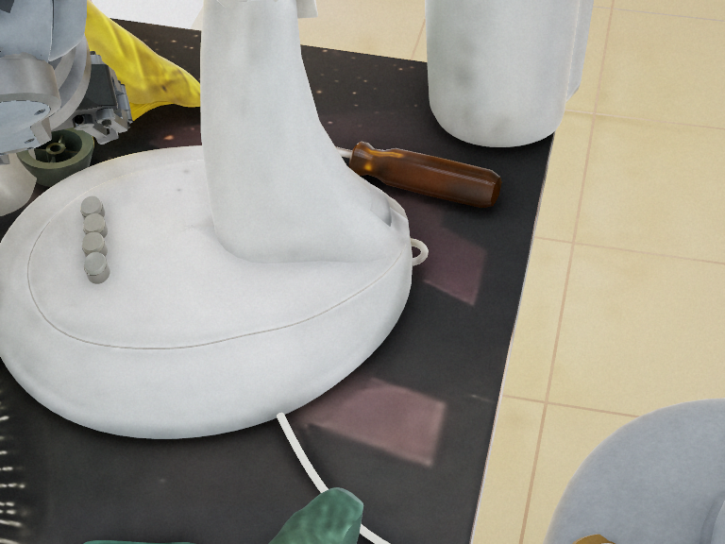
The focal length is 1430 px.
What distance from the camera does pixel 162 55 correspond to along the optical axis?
101.3 centimetres

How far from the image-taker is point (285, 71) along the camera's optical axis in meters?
0.722

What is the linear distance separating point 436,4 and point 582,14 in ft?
0.349

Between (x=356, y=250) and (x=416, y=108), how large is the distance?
0.650 feet

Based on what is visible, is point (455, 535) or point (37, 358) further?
point (37, 358)

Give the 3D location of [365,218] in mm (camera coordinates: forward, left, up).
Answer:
(803, -2, 30)

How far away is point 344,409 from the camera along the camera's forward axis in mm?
774

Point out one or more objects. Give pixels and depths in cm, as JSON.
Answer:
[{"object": "brown handled screwdriver", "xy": [445, 185], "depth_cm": 88.7}, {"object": "white power cord", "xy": [289, 434], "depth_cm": 75.2}, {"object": "white fan stand", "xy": [122, 273], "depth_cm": 78.5}]

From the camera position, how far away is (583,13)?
0.928 metres

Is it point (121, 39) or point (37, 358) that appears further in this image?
point (121, 39)

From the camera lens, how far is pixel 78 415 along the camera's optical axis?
75.5 centimetres

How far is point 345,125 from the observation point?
0.956 metres

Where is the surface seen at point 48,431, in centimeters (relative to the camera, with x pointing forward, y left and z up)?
(76.1, 16.7, -8.5)

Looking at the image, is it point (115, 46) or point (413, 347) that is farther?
point (115, 46)

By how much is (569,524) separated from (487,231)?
1.716ft

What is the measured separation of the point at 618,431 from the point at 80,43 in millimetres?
876

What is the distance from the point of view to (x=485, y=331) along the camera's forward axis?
0.818 meters

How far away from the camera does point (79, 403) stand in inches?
29.68
